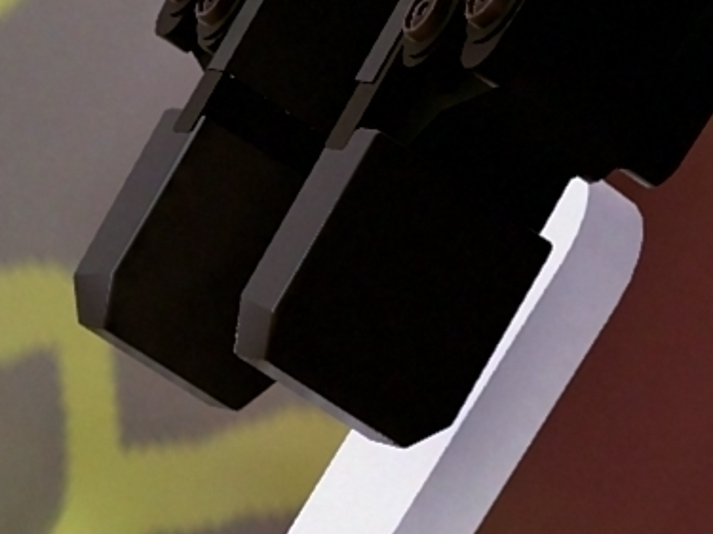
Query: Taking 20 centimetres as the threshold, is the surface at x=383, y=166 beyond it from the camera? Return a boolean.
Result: True
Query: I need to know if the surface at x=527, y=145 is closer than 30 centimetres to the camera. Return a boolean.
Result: False
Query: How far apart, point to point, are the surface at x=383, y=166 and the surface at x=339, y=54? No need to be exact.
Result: About 4 centimetres.
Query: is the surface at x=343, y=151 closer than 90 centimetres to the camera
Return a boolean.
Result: True
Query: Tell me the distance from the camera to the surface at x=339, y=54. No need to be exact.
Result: About 59 centimetres.
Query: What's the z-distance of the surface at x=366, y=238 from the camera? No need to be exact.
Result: About 54 centimetres.
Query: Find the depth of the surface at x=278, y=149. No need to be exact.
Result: About 58 centimetres.
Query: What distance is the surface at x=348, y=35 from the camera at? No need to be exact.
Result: About 59 centimetres.
